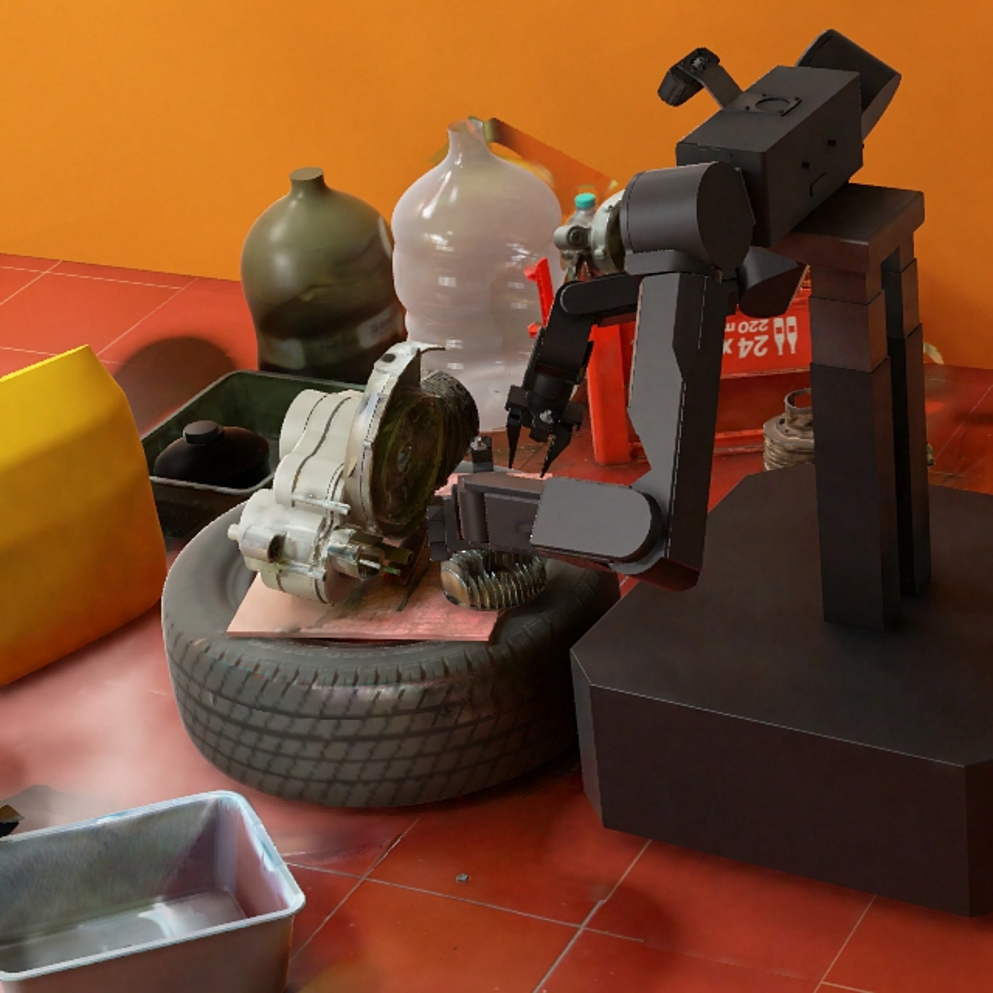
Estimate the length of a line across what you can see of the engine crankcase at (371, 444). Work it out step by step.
Real size ≈ 36.1 cm
Edges: (291, 594), (426, 343)
Size in the image = sqrt((426 - 291)^2 + (594 - 343)^2) = 285 px
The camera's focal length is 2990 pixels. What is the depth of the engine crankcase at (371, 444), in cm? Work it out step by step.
Depth = focal length * real size / size in the image = 2990 * 36.1 / 285 = 378.7 cm
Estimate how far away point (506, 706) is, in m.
3.76
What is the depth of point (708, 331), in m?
3.26
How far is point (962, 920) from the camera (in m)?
3.49
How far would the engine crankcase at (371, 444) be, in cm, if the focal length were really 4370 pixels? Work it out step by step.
Depth = focal length * real size / size in the image = 4370 * 36.1 / 285 = 553.5 cm
